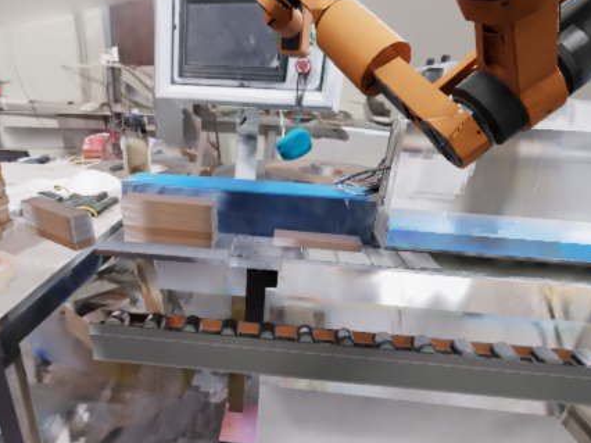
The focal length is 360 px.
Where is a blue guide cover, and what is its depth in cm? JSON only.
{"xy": [254, 185], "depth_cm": 78.0}
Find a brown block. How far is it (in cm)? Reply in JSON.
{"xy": [70, 213], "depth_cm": 70.3}
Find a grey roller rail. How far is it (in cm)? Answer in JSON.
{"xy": [486, 364], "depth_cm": 44.0}
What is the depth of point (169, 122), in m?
2.263
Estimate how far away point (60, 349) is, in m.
1.577
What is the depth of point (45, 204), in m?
0.743
